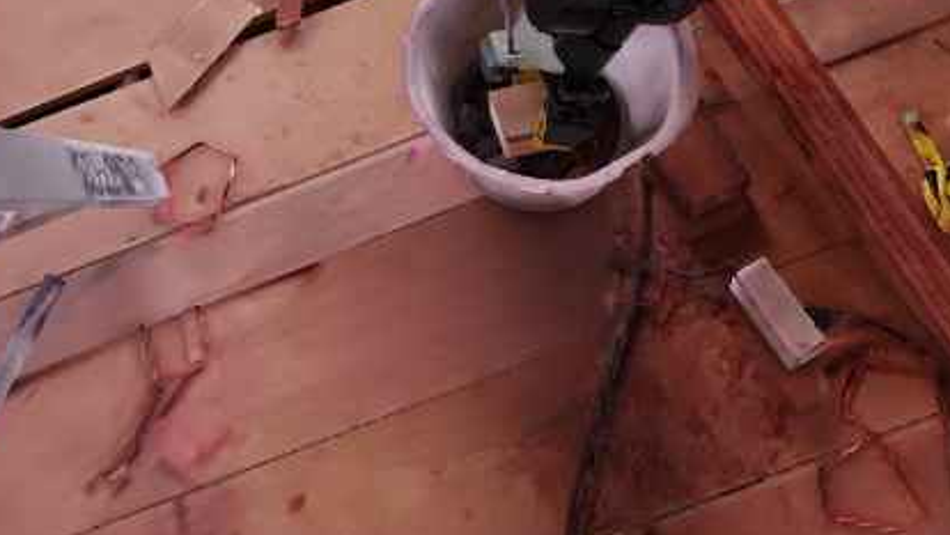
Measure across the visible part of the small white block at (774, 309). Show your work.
Physical size ≈ 10.9 cm
Edge pixels: (745, 268), (809, 358)
Size in pixels = √((809 - 745)² + (358 - 268)²) = 110 px
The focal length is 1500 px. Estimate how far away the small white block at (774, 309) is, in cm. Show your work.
Depth = focal length · physical size / size in pixels = 1500 · 10.9 / 110 = 148.6 cm
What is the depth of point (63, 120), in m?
1.82
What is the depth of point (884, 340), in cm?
156.8
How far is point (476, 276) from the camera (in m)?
1.67
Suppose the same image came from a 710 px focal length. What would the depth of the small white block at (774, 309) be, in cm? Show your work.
Depth = focal length · physical size / size in pixels = 710 · 10.9 / 110 = 70.4 cm
